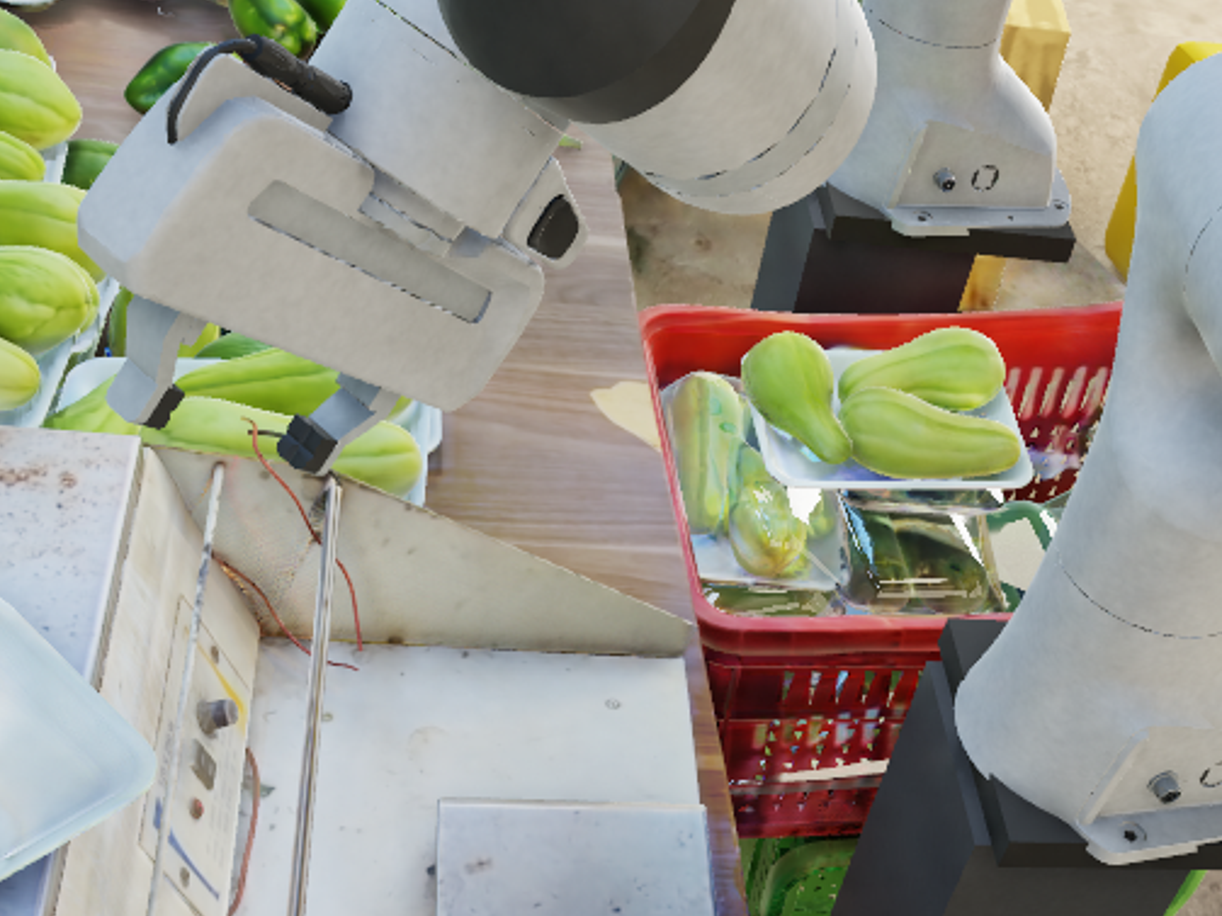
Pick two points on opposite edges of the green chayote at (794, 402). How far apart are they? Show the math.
Real size ≈ 5.6 cm
Edges: (758, 412), (832, 392)
Size in the image = √((832 - 758)² + (412 - 392)²) = 77 px
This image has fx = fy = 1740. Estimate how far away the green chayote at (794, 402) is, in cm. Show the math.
Distance from the camera = focal length × real size / size in the image = 1740 × 5.6 / 77 = 126.5 cm
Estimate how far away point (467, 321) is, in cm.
69.7
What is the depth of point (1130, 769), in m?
0.942
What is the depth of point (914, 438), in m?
1.244
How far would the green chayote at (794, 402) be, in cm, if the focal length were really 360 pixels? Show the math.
Distance from the camera = focal length × real size / size in the image = 360 × 5.6 / 77 = 26.2 cm
